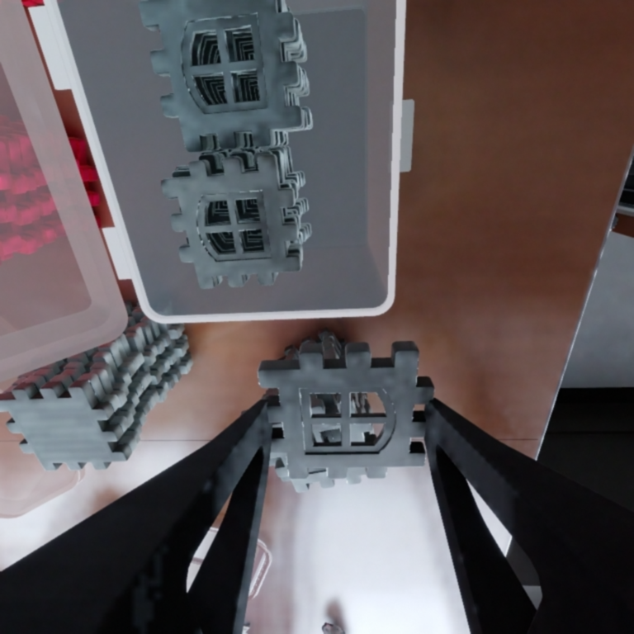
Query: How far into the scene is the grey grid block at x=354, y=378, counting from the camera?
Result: About 10.4 cm.
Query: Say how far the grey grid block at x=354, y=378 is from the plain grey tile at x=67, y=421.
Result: About 14.9 cm.
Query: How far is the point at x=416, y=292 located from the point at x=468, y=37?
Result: About 13.1 cm.
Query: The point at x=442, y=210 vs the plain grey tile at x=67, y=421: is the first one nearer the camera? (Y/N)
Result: N.
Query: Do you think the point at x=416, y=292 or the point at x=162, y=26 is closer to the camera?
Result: The point at x=162, y=26.
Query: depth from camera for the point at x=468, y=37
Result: About 16.3 cm.
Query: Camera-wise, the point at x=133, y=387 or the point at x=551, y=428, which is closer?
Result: The point at x=133, y=387.
